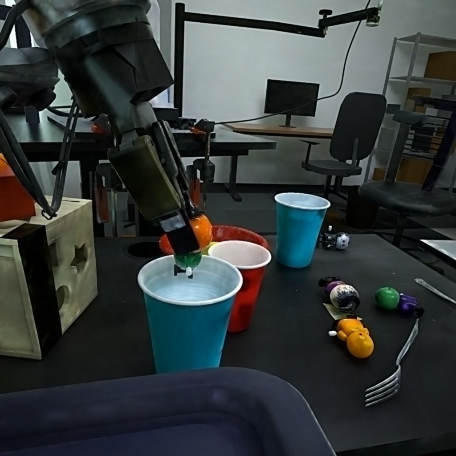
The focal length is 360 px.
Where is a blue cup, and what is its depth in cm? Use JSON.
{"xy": [294, 227], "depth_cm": 59.9}
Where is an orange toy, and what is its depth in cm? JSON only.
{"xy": [362, 350], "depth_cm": 40.6}
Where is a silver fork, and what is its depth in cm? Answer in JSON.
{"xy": [412, 335], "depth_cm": 44.8}
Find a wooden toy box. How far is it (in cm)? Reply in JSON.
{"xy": [39, 279], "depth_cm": 36.6}
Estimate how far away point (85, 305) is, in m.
0.471
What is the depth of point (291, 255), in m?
0.623
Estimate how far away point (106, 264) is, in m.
0.597
